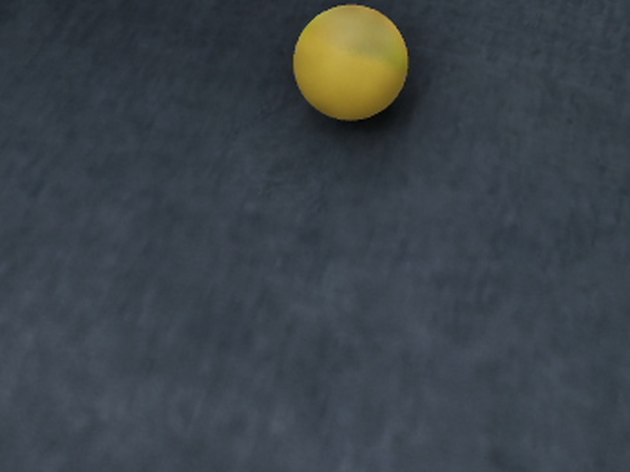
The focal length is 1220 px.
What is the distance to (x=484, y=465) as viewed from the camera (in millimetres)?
474

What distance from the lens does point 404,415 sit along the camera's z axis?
1.592ft

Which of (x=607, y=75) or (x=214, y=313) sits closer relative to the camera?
(x=214, y=313)

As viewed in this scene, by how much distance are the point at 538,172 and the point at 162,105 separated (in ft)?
0.569

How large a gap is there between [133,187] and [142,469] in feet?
0.425

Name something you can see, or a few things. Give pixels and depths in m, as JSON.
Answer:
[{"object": "yellow ball", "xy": [359, 64], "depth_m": 0.508}]

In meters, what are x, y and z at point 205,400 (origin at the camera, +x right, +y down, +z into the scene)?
(-0.045, 0.067, 0.494)

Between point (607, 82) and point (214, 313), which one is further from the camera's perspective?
point (607, 82)

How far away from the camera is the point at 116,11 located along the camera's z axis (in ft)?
1.924

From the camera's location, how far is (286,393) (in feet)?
1.618

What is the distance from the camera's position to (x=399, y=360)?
0.496 m

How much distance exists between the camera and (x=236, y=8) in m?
0.582

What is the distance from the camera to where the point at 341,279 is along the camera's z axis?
1.686 ft

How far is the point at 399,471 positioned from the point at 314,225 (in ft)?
0.374

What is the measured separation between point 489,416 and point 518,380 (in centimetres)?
1.9

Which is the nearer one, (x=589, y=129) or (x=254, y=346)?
(x=254, y=346)

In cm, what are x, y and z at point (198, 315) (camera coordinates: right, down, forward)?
(-4.9, 3.4, 51.1)

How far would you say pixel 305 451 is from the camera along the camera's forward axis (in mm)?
482
